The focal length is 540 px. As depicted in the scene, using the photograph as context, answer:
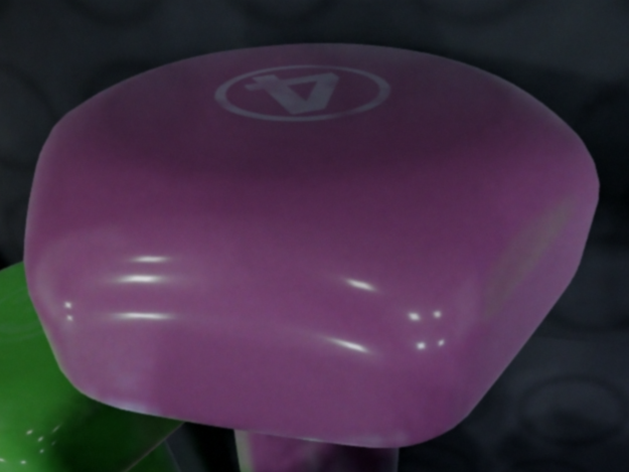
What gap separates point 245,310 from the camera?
4.6cm

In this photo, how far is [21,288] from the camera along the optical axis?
0.402ft

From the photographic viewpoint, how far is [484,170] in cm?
5.2

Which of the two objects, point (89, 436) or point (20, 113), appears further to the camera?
point (20, 113)

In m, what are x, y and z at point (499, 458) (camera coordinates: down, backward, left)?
(0.065, -0.156, -0.054)

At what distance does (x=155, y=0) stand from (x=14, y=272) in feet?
0.236

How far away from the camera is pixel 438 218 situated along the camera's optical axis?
0.156 feet

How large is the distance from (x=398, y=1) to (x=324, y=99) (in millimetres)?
40

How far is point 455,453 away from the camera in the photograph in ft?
0.520

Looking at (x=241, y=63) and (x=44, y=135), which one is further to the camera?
(x=44, y=135)

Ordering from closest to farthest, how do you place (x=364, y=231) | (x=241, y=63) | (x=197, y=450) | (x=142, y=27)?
1. (x=364, y=231)
2. (x=241, y=63)
3. (x=142, y=27)
4. (x=197, y=450)

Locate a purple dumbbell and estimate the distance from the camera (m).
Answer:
(462,210), 0.048 m

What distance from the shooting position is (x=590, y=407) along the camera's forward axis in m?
0.138

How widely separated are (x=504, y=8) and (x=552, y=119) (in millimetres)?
36

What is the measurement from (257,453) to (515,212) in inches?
2.55

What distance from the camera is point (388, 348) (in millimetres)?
45

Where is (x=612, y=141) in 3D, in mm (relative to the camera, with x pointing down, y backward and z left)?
(-18, -100, -56)

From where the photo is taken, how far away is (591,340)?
0.414 feet
